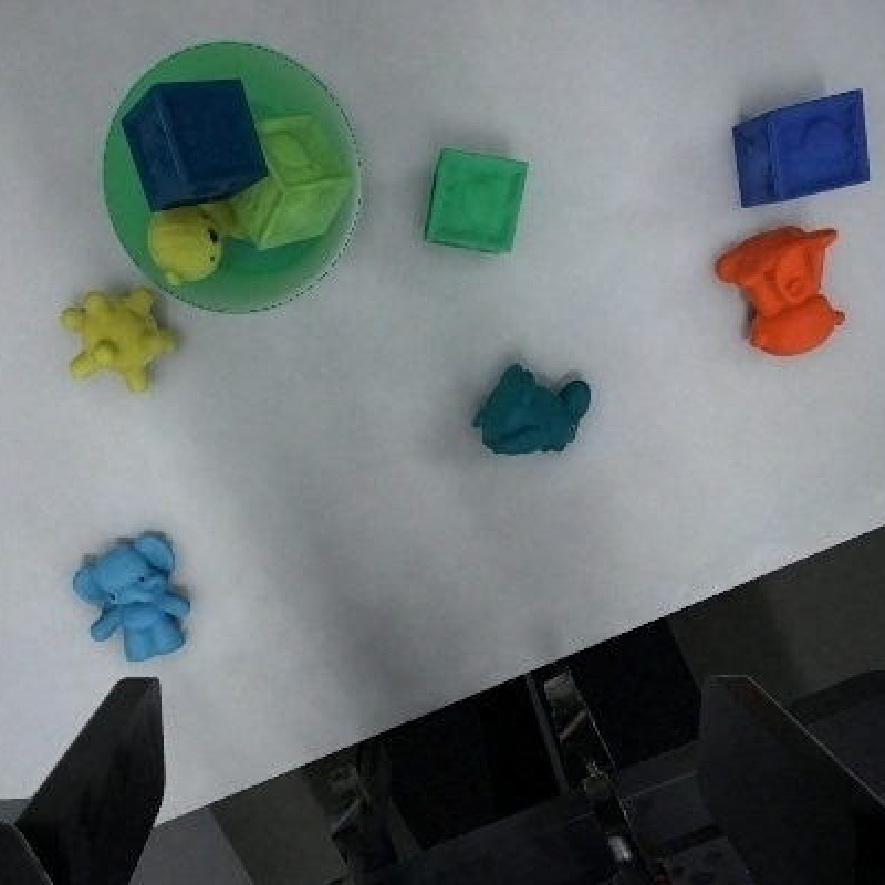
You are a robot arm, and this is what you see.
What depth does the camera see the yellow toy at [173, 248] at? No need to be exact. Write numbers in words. forty-five centimetres
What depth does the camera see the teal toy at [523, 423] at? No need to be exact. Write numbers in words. fifty centimetres
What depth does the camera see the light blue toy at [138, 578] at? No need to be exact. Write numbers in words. fifty-five centimetres
